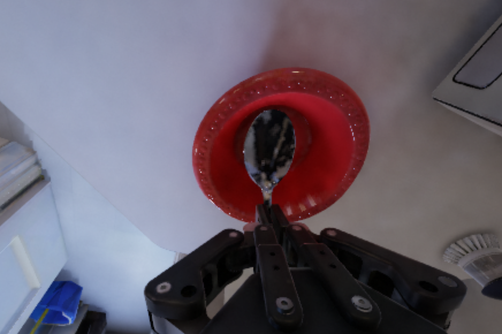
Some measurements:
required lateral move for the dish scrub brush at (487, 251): Right.
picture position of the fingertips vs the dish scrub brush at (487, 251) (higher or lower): Higher.
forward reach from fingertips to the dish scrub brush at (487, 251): 9.1 centimetres.
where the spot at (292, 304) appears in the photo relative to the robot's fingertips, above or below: Below.
